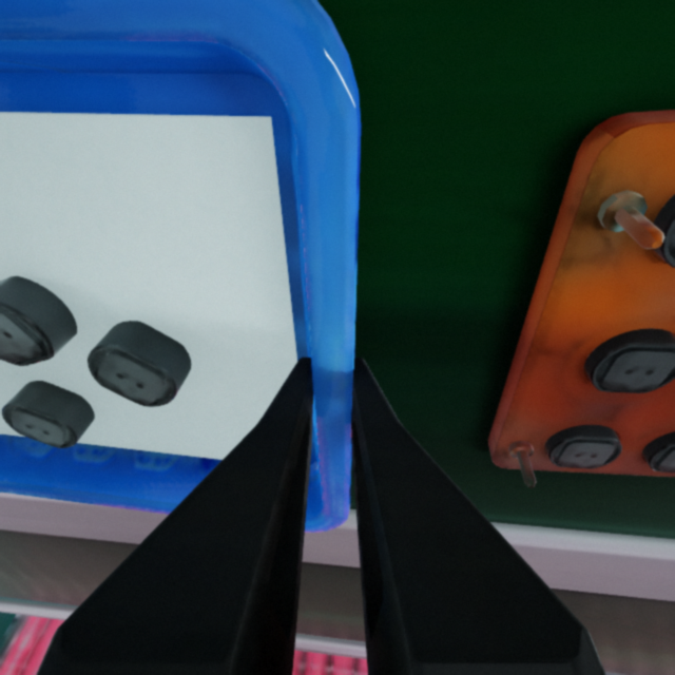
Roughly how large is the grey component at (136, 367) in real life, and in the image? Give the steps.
True span ≈ 2.5 cm
Opposite edges: (122, 396), (156, 329)
Span in pixels = √((156 - 122)² + (396 - 329)²) = 75 px
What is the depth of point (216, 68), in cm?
7.2
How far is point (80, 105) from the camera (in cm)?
8.3
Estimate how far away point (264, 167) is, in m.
0.085
